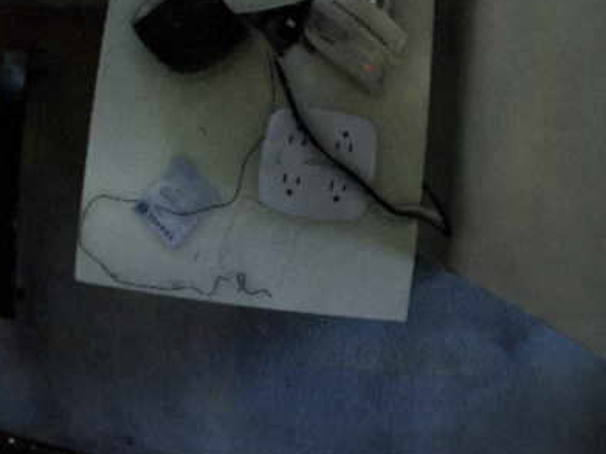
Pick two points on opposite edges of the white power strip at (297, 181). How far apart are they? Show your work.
Actual size ~ 7.1 cm
Endpoints: (270, 207), (325, 156)
Size in the image = sqrt((325 - 270)**2 + (207 - 156)**2) = 75 px
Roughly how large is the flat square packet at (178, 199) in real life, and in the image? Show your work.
Actual size ~ 7.5 cm
Endpoints: (151, 227), (201, 177)
Size in the image = sqrt((201 - 151)**2 + (227 - 177)**2) = 71 px
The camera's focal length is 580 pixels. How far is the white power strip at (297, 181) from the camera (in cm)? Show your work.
Depth = focal length * actual size / size in the image = 580 * 7.1 / 75 = 54.9 cm
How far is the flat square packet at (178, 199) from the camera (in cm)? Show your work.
Depth = focal length * actual size / size in the image = 580 * 7.5 / 71 = 61.3 cm
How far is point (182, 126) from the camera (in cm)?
60.7
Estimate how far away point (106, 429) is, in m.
1.271
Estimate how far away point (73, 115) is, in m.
1.333
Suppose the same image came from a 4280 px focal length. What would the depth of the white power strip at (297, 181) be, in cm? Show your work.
Depth = focal length * actual size / size in the image = 4280 * 7.1 / 75 = 405.2 cm
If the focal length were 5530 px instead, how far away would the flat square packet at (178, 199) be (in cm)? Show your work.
Depth = focal length * actual size / size in the image = 5530 * 7.5 / 71 = 584.2 cm
